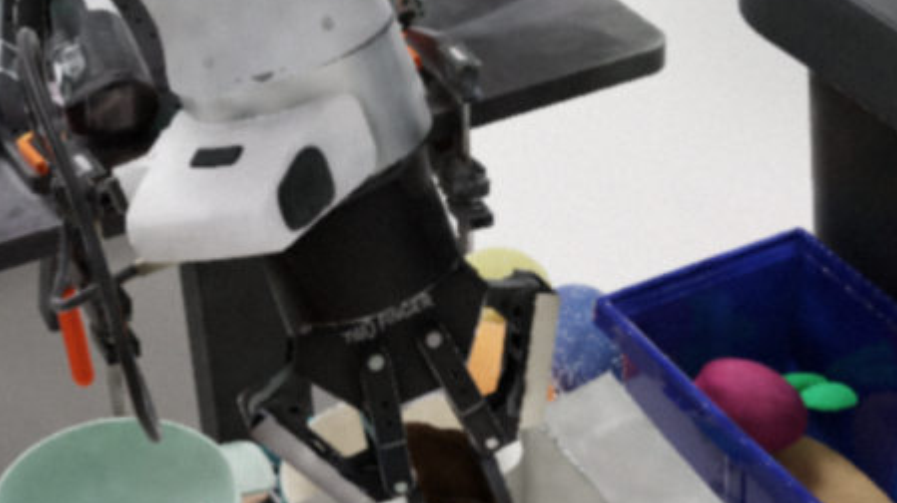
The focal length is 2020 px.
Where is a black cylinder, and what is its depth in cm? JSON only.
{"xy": [114, 66], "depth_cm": 129.4}
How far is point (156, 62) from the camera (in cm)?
138.3
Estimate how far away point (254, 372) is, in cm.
149.8
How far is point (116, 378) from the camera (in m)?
1.302
